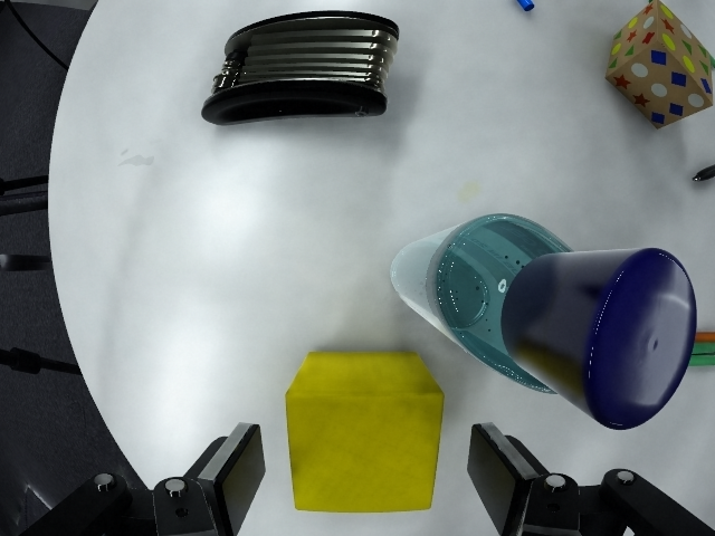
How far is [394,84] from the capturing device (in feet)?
0.466

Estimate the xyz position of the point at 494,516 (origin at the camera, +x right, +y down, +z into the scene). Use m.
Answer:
(0.040, 0.072, 0.070)

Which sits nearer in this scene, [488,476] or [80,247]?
[488,476]

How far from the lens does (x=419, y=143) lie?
143 millimetres

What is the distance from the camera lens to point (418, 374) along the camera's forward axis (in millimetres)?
111

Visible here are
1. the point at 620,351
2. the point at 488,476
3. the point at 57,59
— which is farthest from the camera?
the point at 57,59

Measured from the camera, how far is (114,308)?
0.472ft

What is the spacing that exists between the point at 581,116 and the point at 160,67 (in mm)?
244

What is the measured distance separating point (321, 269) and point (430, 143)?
0.253 ft

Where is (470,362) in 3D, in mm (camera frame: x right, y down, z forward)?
(53, 44, 144)

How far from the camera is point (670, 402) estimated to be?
5.70 inches

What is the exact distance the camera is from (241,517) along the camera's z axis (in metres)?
0.072

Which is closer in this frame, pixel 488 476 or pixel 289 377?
pixel 488 476

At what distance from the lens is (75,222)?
0.470ft

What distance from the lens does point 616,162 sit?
0.467 ft

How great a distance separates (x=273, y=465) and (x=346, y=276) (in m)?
0.106

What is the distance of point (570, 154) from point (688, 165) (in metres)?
0.127
